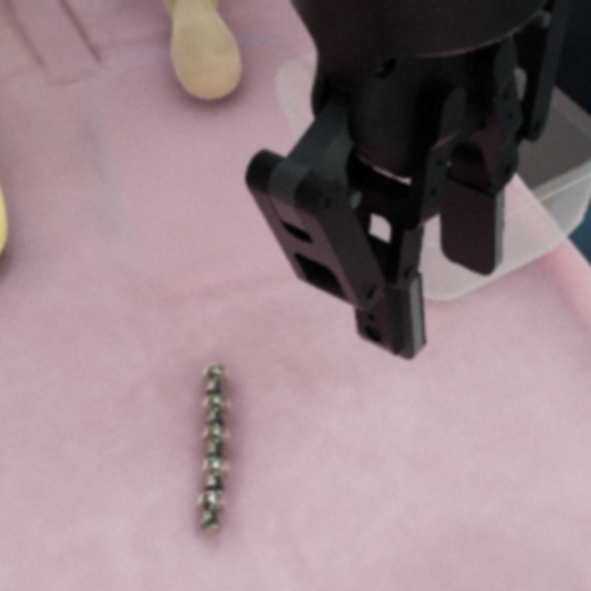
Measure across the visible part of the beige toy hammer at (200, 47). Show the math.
Physical size ≈ 3.3 cm
Endpoints: (171, 52), (235, 43)
Size in the image = sqrt((235 - 171)^2 + (52 - 43)^2) = 65 px
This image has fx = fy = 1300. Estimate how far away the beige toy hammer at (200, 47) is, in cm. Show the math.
Depth = focal length * physical size / size in the image = 1300 * 3.3 / 65 = 66.0 cm
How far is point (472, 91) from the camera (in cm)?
38.9
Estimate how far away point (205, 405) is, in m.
0.53
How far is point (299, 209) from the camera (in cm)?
34.5
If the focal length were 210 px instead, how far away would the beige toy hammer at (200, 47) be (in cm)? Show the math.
Depth = focal length * physical size / size in the image = 210 * 3.3 / 65 = 10.7 cm
